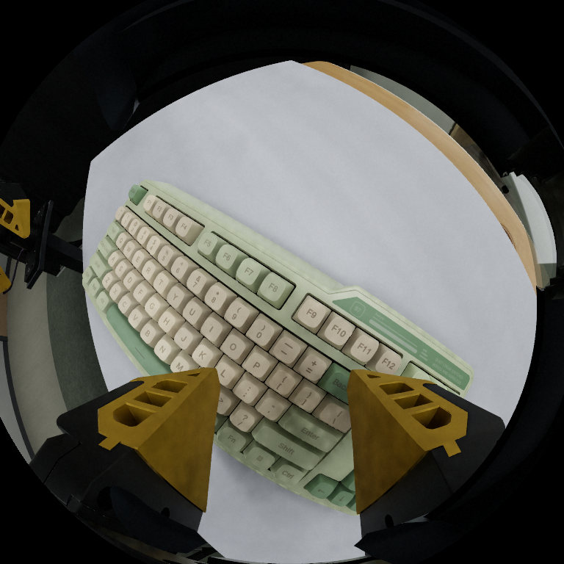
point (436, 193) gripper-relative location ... 6.6 inches right, 4.1 inches up, 5.3 inches forward
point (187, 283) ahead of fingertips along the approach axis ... 2.4 inches
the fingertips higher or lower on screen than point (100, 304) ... Lower
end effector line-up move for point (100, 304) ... 6.9 inches left, 0.0 inches up
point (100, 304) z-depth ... 6.0 inches
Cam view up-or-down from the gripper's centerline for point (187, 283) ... Up
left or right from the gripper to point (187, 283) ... Left
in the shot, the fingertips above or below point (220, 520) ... Above
